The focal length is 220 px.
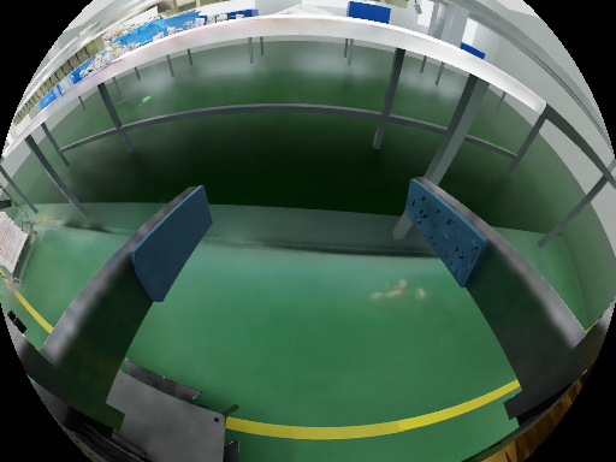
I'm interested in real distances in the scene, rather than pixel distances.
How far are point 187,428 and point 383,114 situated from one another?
1.514 m

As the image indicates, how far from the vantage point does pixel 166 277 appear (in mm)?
61

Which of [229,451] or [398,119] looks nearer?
[229,451]

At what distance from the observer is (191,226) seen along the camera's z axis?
80 mm

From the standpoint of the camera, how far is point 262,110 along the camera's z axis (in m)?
1.092

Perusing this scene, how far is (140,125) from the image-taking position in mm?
1099

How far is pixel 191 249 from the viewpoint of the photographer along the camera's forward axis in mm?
79

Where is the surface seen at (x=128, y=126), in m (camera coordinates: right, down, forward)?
(-1.328, -0.769, 1.087)

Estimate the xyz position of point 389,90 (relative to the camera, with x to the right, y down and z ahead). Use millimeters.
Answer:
(431, -745, 935)

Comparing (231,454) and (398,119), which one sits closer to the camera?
(231,454)

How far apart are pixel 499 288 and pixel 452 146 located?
2.051ft

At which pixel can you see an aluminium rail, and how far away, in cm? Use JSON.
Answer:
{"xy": [450, 34], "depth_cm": 21.6}

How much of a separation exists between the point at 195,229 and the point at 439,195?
99 mm

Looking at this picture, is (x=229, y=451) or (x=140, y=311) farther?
(x=229, y=451)

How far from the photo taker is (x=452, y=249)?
6.0cm

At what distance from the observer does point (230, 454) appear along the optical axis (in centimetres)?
34.6

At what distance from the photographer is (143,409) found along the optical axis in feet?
0.931
